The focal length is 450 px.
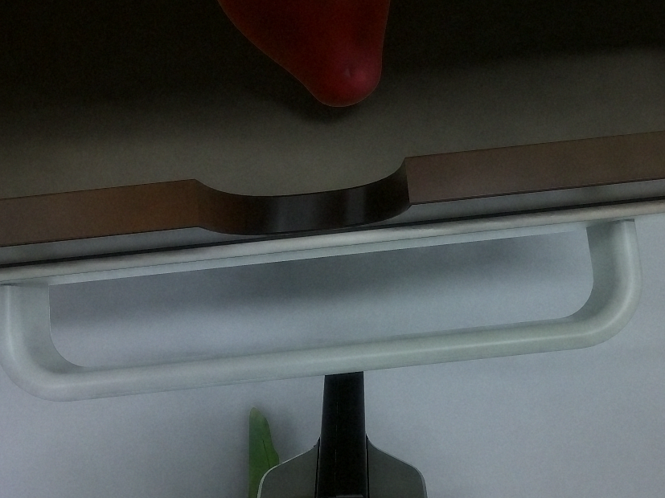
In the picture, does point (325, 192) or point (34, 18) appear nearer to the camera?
point (325, 192)

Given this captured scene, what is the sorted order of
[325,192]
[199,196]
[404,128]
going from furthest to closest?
1. [404,128]
2. [325,192]
3. [199,196]

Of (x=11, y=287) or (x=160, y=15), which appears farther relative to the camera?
(x=160, y=15)

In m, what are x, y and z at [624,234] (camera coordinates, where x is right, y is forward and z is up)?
(0.073, 0.109, 0.004)

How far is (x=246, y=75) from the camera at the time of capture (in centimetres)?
16.4

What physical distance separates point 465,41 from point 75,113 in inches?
5.67

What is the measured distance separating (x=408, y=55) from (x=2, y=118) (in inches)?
5.88

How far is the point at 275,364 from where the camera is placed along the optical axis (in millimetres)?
111

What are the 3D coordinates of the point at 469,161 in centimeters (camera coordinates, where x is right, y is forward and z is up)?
(2.6, 8.3, 1.6)

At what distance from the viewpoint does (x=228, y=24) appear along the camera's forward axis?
0.166m

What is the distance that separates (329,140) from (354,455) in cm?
10.5

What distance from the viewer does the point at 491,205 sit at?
0.092m

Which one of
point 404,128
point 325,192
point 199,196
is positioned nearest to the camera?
point 199,196

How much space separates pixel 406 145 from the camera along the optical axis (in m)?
0.159

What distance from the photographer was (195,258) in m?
0.107

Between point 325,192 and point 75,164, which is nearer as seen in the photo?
point 325,192

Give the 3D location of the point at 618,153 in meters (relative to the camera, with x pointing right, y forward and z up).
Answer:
(0.053, 0.081, 0.018)

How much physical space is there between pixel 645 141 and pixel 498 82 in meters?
0.088

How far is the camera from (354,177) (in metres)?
0.159

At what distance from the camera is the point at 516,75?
0.159m

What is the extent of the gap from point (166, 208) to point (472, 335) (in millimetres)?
76

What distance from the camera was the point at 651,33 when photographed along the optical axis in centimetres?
15.8

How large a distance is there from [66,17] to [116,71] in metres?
0.029
